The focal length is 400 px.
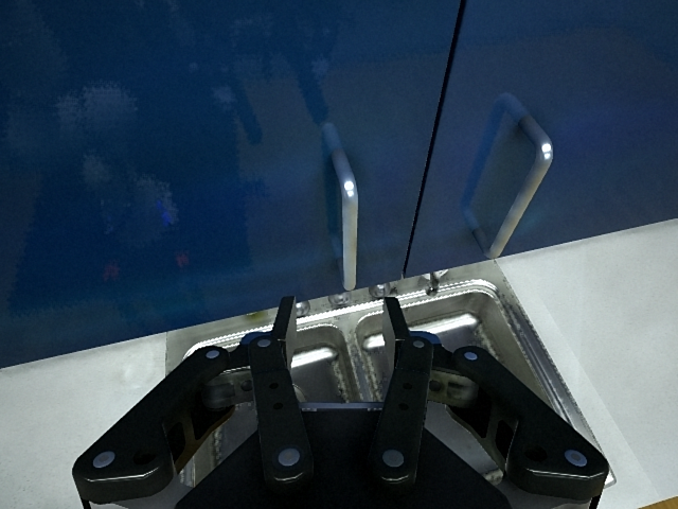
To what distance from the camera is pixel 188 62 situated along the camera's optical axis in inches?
6.01

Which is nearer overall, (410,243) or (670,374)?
(410,243)

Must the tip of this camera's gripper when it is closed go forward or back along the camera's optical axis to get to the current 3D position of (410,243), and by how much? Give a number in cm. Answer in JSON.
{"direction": "forward", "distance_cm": 10.1}

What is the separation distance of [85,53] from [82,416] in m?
0.915

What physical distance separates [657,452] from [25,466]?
48.52 inches

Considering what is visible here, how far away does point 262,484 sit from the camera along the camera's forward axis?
9.9cm

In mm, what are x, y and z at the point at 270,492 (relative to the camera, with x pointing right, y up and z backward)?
(-17, -58, -97)

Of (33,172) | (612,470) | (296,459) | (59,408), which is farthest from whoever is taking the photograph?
(59,408)

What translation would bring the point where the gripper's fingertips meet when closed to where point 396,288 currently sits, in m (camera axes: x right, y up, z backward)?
(0.142, -0.056, -0.779)

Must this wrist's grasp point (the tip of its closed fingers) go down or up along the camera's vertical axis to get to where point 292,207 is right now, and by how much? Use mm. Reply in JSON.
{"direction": "up", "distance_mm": 57}

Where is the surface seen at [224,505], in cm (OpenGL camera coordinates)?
(-2.7, -6.0, -9.4)

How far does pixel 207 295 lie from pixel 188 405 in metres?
0.167

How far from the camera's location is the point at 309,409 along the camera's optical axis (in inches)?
5.07

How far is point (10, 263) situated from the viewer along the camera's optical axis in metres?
0.216

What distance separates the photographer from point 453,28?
0.549 feet

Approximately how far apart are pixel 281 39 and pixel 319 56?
1.7 cm

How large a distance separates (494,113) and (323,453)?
0.188 metres

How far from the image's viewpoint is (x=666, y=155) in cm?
28.3

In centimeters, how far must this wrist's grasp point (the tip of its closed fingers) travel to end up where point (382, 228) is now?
9.2

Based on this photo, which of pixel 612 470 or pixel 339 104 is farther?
pixel 612 470

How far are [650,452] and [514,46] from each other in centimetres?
92.2

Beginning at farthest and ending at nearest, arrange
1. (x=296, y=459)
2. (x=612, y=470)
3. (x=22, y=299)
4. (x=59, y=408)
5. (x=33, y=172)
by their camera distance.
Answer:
(x=59, y=408) → (x=612, y=470) → (x=22, y=299) → (x=33, y=172) → (x=296, y=459)

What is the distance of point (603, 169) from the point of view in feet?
0.913

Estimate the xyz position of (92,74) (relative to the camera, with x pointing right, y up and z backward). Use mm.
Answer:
(-92, 67, -148)

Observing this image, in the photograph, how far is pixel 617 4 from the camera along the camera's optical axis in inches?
6.96

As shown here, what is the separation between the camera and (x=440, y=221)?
0.925 ft

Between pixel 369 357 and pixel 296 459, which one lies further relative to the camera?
pixel 369 357
